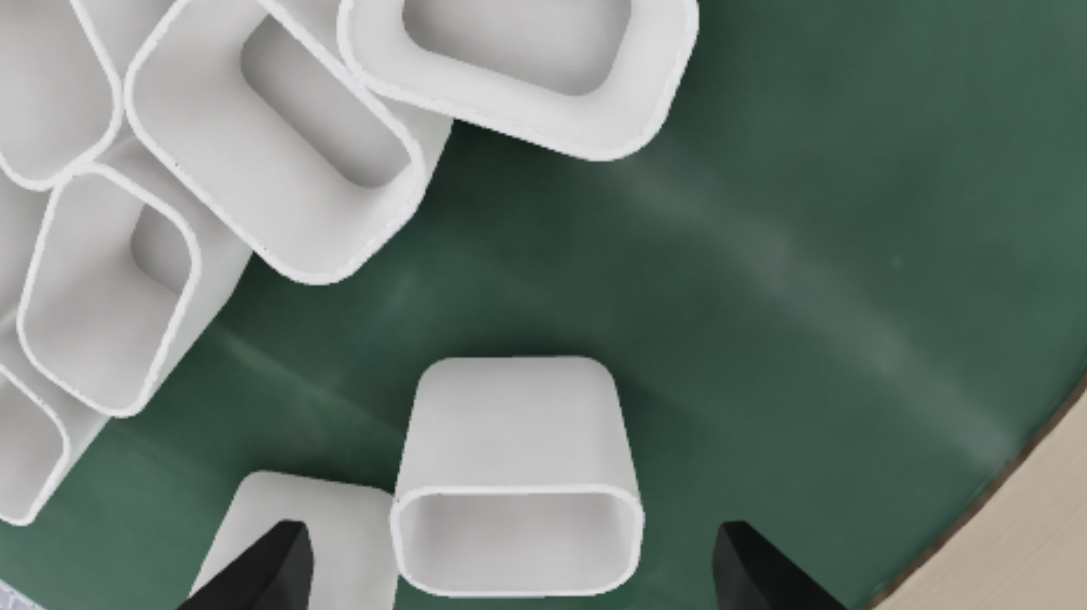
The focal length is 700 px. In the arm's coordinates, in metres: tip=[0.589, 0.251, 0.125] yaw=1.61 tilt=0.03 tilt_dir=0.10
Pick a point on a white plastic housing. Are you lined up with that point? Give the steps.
White plastic housing: pixel (494, 461)
Going straight down, the gripper lands at: (513, 404)
Gap right in the picture ≈ -0.003 m
Gap up in the picture ≈ 0.011 m (measured in the arm's xy plane; from this camera angle, the point appears below the landing spot)
Picture right, in the arm's axes = (cos(yaw), sin(yaw)) = (cos(1.61), sin(1.61)) = (-0.039, 0.999)
Picture up, in the arm's axes = (-sin(yaw), cos(yaw)) = (-0.999, -0.039)
Move = gap right × picture right + gap up × picture up = -0.003 × (-0.039, 0.999) + 0.011 × (-0.999, -0.039) = (-0.011, -0.003) m
New position = tip + move = (0.589, 0.251) + (-0.011, -0.003) = (0.578, 0.248) m
Length of the move = √((-0.011)² + (-0.003)²) = 0.011 m
Lined up (within 0.02 m)? 0.011 < 0.02, so yes
